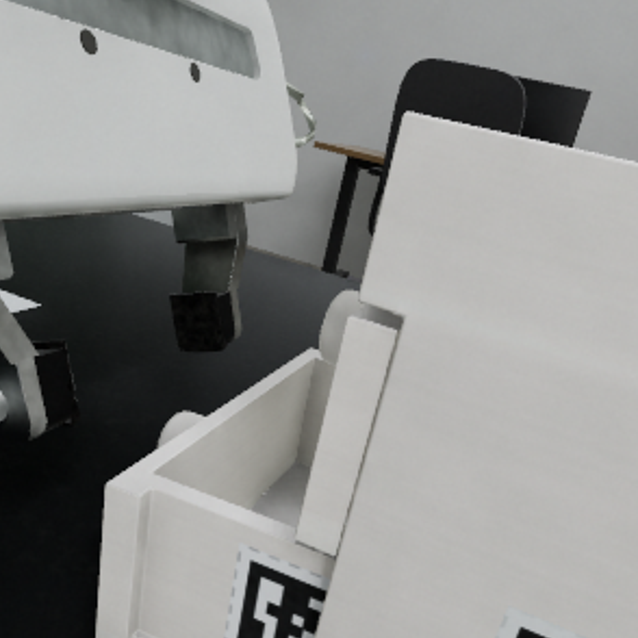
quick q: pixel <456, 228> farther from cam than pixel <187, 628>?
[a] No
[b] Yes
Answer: a
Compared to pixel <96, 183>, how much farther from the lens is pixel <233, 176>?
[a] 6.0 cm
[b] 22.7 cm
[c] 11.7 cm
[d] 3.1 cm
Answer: a
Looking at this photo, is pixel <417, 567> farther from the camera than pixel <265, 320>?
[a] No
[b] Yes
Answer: a
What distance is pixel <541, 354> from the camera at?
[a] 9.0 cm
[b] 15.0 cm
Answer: a
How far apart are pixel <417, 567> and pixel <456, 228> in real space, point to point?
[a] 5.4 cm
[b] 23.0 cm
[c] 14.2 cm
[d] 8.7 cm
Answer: a
